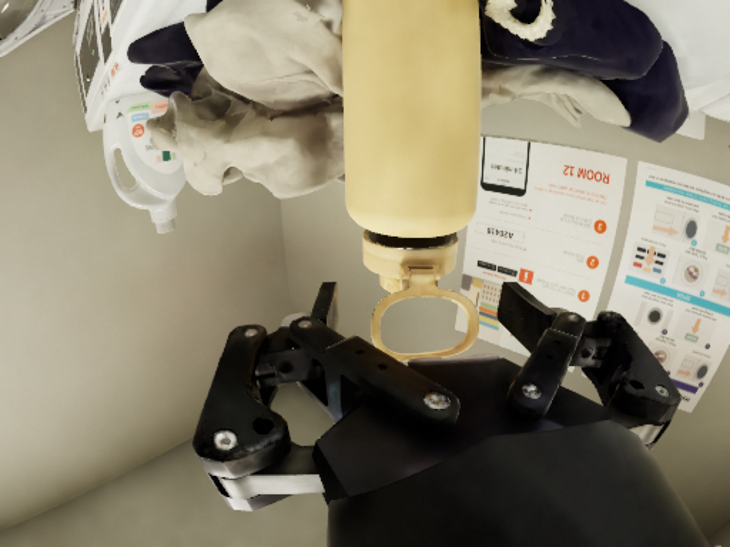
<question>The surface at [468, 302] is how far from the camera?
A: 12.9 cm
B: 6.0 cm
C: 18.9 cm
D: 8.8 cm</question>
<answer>C</answer>
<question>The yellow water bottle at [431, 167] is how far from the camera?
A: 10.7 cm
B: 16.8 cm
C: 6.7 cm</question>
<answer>B</answer>
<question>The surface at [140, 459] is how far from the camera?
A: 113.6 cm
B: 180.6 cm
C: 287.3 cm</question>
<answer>A</answer>
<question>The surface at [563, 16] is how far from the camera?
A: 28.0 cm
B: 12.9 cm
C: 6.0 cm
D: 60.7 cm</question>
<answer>B</answer>
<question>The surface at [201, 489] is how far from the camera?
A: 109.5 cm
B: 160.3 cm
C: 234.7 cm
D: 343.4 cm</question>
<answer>A</answer>
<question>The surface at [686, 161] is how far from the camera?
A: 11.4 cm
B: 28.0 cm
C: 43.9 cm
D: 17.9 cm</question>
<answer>C</answer>
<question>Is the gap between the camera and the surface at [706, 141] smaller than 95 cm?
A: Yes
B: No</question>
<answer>A</answer>
